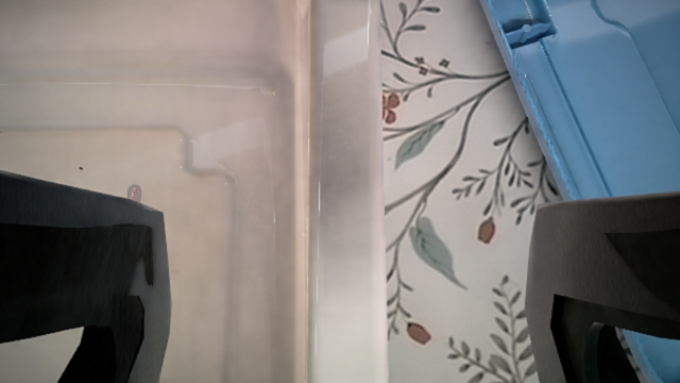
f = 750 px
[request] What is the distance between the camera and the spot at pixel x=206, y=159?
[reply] approximately 31.2 cm
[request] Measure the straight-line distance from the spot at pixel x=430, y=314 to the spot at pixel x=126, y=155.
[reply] approximately 14.0 cm
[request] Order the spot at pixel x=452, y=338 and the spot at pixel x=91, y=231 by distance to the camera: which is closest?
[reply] the spot at pixel x=91, y=231
